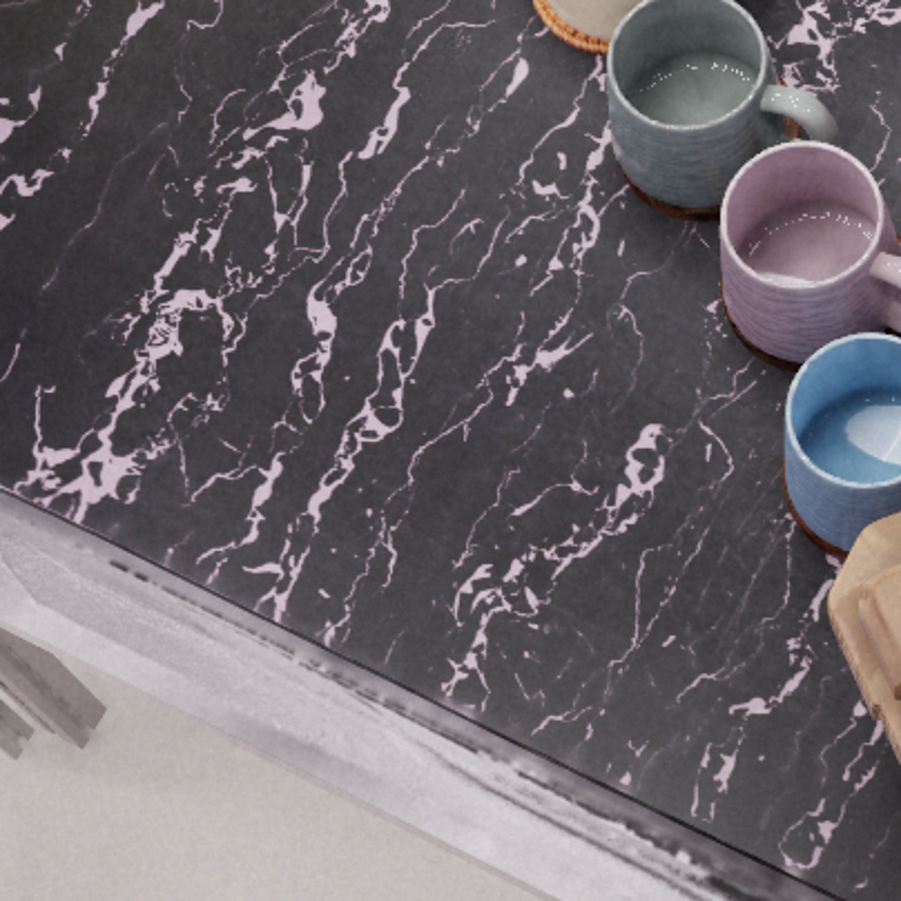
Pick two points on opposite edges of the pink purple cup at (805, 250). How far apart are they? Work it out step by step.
Physical size ≈ 9.9 cm
Endpoints: (720, 266), (896, 234)
Size in pixels = sqrt((896 - 720)^2 + (266 - 234)^2) = 179 px
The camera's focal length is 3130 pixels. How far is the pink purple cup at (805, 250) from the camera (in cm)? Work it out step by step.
Depth = focal length * physical size / size in pixels = 3130 * 9.9 / 179 = 173.1 cm
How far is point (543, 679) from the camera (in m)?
1.752
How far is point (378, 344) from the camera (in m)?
1.835
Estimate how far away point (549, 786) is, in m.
1.751
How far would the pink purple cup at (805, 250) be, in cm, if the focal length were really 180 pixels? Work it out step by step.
Depth = focal length * physical size / size in pixels = 180 * 9.9 / 179 = 10.0 cm
